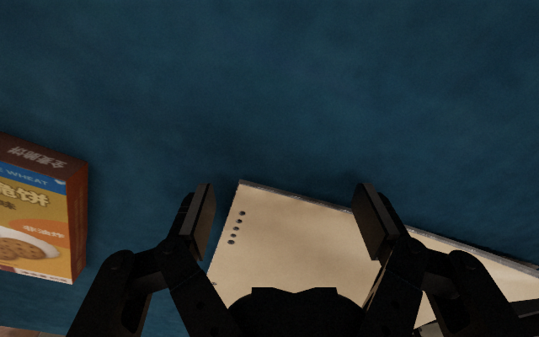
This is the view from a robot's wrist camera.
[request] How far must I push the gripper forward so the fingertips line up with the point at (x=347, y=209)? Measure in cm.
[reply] It's 0.7 centimetres.
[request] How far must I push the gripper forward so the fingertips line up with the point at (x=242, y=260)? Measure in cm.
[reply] It's 0.6 centimetres.
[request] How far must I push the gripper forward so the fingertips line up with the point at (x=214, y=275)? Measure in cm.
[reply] It's 0.7 centimetres.
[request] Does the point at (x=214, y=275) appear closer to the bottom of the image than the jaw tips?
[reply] Yes.
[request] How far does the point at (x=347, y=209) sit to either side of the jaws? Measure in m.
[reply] About 0.049 metres to the right.
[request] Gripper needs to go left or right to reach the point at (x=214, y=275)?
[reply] Left, judging by the image.
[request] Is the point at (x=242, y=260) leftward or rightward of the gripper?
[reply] Confirmed: left.
